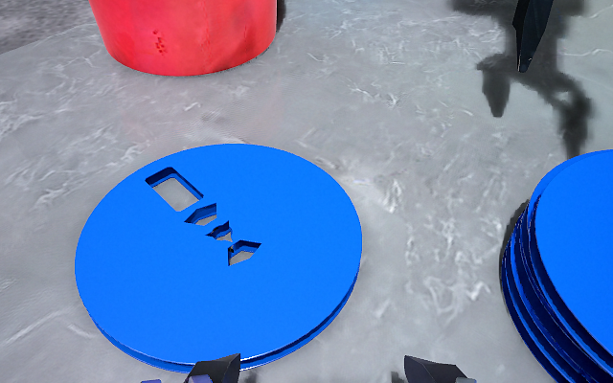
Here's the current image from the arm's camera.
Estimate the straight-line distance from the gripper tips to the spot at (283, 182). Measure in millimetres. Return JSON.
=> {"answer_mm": 157}
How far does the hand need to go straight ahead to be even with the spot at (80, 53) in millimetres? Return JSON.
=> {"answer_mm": 277}
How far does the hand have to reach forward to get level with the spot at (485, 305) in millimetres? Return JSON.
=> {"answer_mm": 78}
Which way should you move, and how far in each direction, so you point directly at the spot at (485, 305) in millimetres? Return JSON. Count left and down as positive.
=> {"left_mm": -99, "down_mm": -7}
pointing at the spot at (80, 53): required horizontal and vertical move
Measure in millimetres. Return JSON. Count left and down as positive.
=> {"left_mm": 227, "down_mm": -215}
